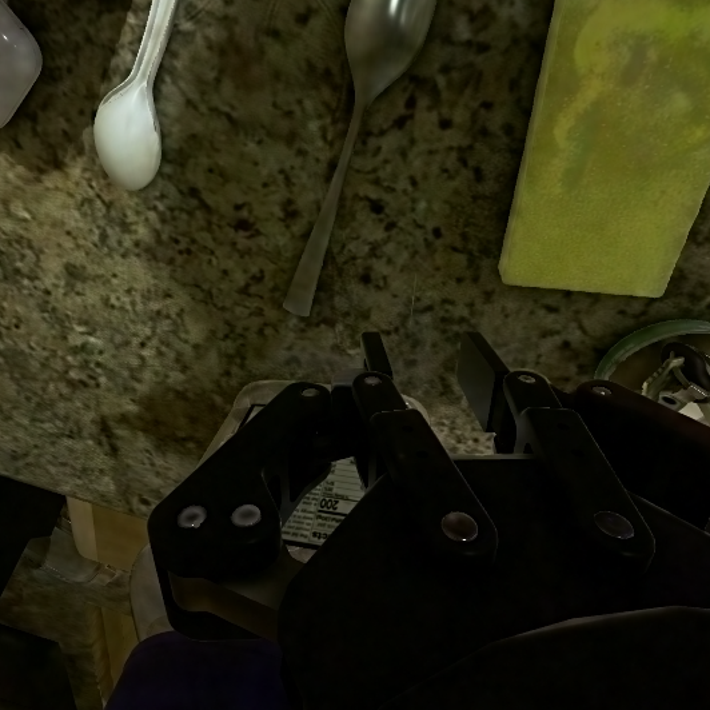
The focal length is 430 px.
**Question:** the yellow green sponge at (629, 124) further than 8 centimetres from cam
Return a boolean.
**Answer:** true

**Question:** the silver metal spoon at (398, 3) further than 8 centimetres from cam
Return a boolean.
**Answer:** true

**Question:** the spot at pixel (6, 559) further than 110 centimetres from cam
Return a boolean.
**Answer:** false

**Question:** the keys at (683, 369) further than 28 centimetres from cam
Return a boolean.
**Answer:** false

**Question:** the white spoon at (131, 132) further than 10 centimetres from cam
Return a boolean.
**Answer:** true

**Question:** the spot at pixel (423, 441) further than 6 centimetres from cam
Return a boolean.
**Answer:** true

